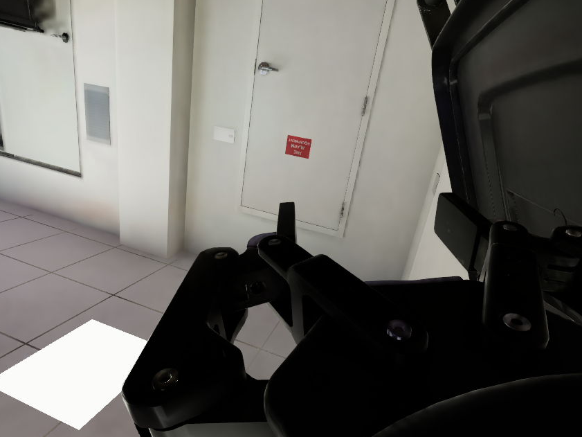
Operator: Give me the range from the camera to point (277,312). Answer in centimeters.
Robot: Close to 11.4 centimeters.
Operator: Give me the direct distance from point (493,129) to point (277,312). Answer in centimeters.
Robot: Close to 42.1 centimeters.
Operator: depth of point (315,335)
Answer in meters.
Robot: Point (315,335) sits about 0.077 meters away.
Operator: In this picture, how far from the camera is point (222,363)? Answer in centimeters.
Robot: The camera is 6.9 centimeters from point (222,363).
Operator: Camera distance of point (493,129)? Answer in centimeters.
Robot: Roughly 40.6 centimeters.
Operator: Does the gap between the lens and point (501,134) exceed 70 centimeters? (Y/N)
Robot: N.
